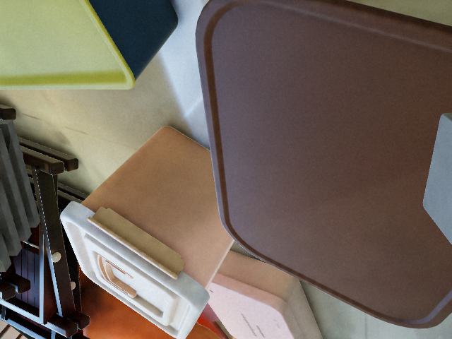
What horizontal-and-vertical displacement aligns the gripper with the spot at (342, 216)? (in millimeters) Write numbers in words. Right: seventy millimetres and down: one hundred eleven millimetres.
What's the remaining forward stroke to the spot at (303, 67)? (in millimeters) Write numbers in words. One hundred twenty-seven millimetres.
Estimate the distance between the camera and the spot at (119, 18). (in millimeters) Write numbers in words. Three hundred sixty-one millimetres.
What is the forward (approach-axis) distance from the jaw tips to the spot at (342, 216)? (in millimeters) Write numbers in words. One hundred fifty-three millimetres.
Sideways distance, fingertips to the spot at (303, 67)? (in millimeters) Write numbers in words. Right: thirty-four millimetres.
